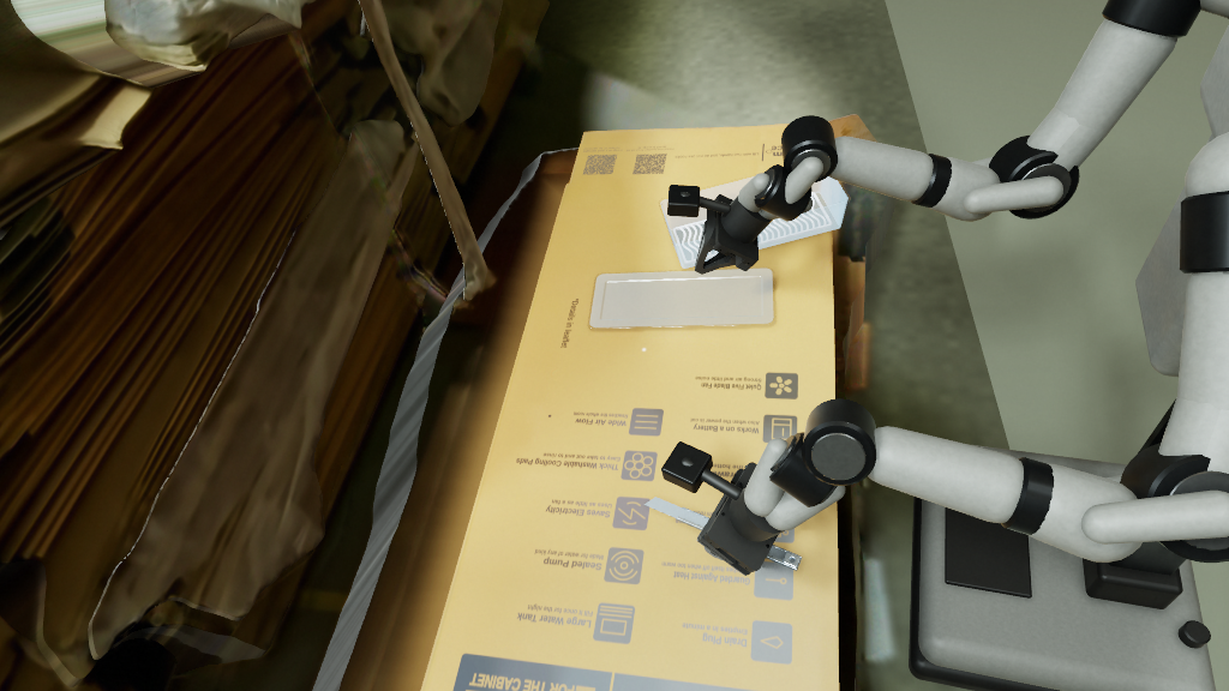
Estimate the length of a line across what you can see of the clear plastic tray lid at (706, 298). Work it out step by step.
Actual size ≈ 28.9 cm
Opposite edges: (590, 301), (775, 297)
Size in pixels = √((775 − 590)² + (301 − 297)²) = 185 px
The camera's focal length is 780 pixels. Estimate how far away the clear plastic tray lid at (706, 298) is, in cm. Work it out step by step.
Depth = focal length × actual size / size in pixels = 780 × 28.9 / 185 = 121.8 cm
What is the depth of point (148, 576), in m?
1.378
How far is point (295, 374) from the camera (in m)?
1.760
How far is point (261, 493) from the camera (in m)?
1.631
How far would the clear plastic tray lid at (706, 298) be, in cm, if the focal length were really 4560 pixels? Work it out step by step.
Depth = focal length × actual size / size in pixels = 4560 × 28.9 / 185 = 712.3 cm
